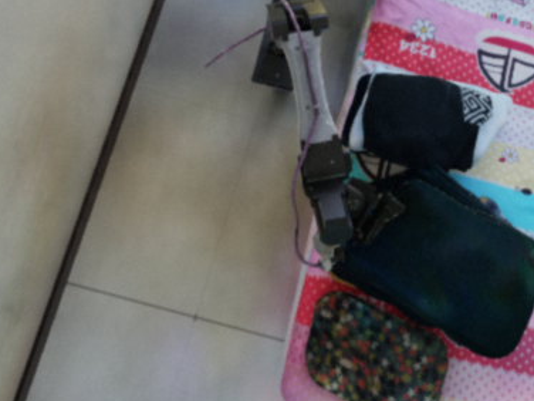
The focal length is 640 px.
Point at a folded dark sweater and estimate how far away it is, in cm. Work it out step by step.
Pixel: (496, 303)
Edges: (419, 315), (486, 213)
Size in pixels = sqrt((486 - 419)**2 + (315 - 213)**2) = 122 px
Physical size ~ 24.2 cm
Depth = focal length * physical size / size in pixels = 640 * 24.2 / 122 = 127.0 cm
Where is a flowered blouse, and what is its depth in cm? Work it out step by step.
Pixel: (375, 383)
Edges: (309, 330), (441, 394)
Size in pixels = sqrt((441 - 309)**2 + (394 - 330)**2) = 147 px
Physical size ~ 31.7 cm
Depth = focal length * physical size / size in pixels = 640 * 31.7 / 147 = 138.0 cm
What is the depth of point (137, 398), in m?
1.80
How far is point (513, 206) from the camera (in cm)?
149.4
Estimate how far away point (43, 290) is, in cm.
168.6
